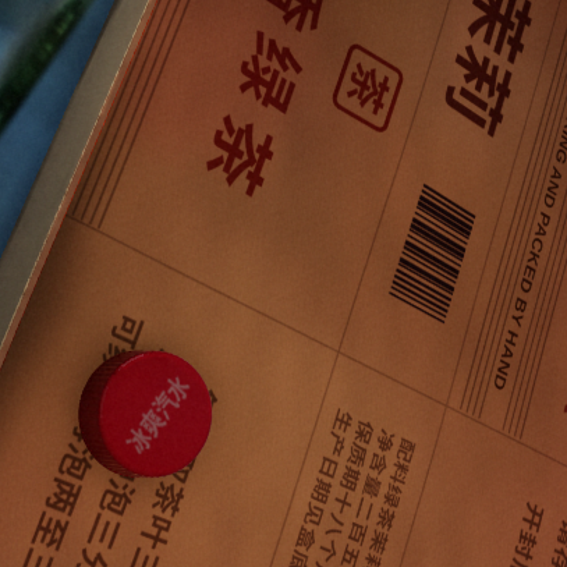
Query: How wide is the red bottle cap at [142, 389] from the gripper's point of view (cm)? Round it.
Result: 3
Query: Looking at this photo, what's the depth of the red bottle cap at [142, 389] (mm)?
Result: 268
